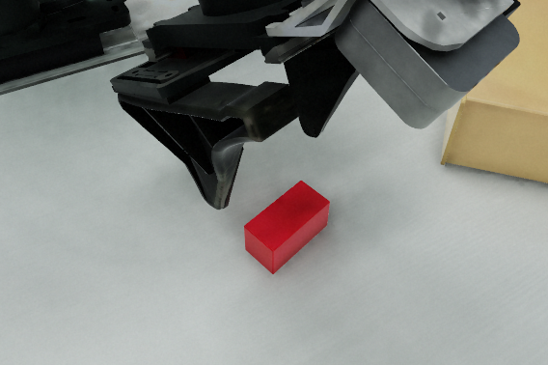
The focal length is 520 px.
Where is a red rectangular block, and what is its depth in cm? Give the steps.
Location: (297, 206)
Endpoints: (252, 255), (320, 194)
Size in pixels = √((320 − 252)² + (255 − 194)²) = 91 px
True size ≈ 5.6 cm
Depth = focal length × true size ÷ size in pixels = 520 × 5.6 ÷ 91 = 32.0 cm
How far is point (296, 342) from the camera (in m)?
0.28
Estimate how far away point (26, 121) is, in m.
0.40
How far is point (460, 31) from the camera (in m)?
0.14
